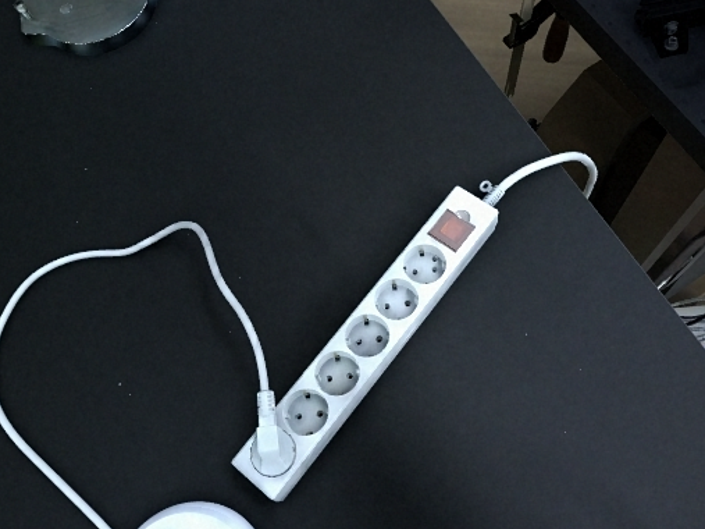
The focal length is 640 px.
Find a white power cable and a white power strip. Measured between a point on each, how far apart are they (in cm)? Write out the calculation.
White power cable: pixel (570, 156), depth ≈ 65.3 cm
White power strip: pixel (308, 401), depth ≈ 56.0 cm
Gap in the image plane ≈ 34.9 cm
Depth gap = 65.3 − 56.0 = 9.3 cm
Total distance = √(gap in the image plane² + depth gap²) = √(34.9² + 9.3²) = 36.1 cm
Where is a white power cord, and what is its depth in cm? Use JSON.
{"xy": [24, 286], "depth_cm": 65.3}
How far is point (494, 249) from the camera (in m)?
0.620
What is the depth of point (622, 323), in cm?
57.9
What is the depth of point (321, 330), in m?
0.608
